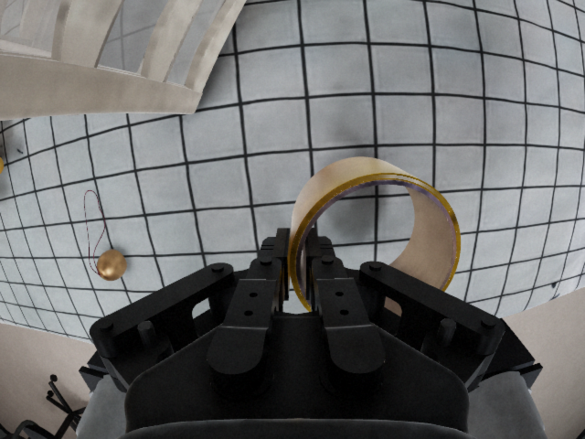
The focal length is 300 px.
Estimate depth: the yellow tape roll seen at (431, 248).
roughly 159 mm
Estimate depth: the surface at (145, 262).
roughly 247 mm
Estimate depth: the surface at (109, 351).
roughly 68 mm
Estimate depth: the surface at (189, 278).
roughly 102 mm
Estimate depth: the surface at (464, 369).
roughly 65 mm
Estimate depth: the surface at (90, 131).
roughly 208 mm
